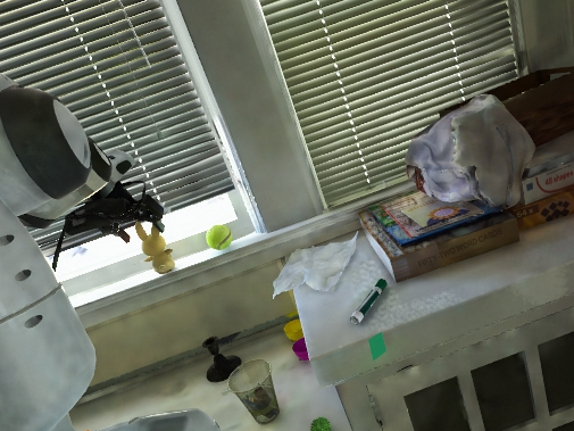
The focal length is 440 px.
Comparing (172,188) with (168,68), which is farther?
(172,188)

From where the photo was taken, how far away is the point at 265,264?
113.9 centimetres

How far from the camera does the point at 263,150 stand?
3.416 feet

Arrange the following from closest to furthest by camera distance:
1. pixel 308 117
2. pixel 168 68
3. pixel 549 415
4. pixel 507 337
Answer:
1. pixel 507 337
2. pixel 549 415
3. pixel 168 68
4. pixel 308 117

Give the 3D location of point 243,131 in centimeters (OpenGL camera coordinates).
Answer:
(-9.8, 19.3, -102.5)

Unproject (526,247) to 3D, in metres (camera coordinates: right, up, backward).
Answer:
(0.440, -0.058, -0.773)

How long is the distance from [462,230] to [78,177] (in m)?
0.656

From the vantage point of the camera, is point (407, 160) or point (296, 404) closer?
point (296, 404)

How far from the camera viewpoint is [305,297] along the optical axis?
2.914ft

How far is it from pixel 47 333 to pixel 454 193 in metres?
0.758

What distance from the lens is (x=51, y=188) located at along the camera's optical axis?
0.412 m

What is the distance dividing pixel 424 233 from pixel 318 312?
255 mm

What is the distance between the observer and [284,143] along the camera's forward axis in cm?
104.1

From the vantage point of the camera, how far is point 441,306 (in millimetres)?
702

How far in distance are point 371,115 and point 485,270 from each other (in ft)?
1.581

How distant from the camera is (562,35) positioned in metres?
1.023

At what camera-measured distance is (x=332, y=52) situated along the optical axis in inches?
39.67
